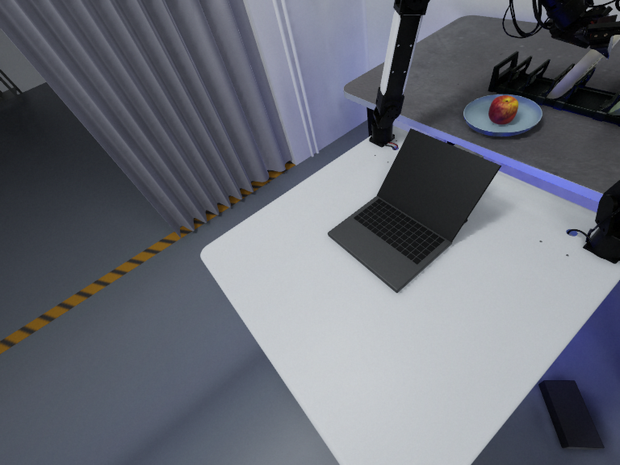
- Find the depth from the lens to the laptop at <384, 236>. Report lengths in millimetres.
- 706mm
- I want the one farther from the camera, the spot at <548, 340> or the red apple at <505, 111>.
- the red apple at <505, 111>
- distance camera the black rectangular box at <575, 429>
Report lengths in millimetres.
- 966mm
